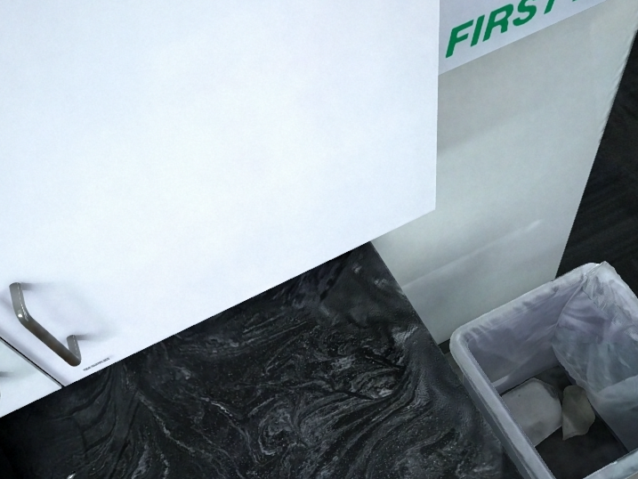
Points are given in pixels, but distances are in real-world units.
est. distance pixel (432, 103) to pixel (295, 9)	7.4 inches
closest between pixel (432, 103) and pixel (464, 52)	Pixel (432, 103)
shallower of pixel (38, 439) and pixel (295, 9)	Pixel (295, 9)
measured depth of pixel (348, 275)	48.3 inches
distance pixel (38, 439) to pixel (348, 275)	25.0 inches
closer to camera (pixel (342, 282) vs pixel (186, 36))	Pixel (186, 36)
